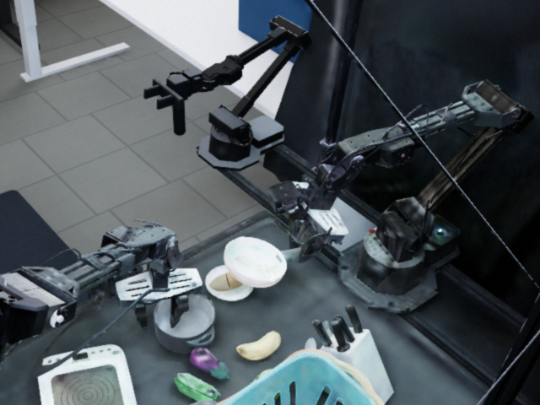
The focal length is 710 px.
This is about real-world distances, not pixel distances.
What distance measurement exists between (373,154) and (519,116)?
282 mm

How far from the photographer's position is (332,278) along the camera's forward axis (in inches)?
59.25

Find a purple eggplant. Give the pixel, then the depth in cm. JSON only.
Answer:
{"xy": [202, 363], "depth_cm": 126.5}

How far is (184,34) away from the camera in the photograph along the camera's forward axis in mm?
2362

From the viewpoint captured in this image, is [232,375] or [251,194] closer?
[232,375]

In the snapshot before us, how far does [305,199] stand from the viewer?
1.217 metres

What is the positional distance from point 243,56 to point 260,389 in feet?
2.631

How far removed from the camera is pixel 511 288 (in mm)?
1460

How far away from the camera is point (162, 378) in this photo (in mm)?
1266

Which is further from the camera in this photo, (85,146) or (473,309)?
(85,146)

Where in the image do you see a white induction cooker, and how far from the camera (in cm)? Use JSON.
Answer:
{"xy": [75, 392], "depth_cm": 118.6}

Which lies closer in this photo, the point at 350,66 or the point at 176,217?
the point at 350,66

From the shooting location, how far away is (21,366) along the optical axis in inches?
49.35

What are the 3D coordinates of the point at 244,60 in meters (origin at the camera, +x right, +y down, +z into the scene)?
(-0.059, -0.324, 1.623)

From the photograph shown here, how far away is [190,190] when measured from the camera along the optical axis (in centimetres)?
287.7

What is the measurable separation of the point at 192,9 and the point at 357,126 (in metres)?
1.139

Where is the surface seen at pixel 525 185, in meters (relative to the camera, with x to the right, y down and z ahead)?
(0.485, -0.033, 1.378)

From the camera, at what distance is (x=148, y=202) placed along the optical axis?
9.170ft

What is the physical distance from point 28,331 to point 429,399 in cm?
76.1
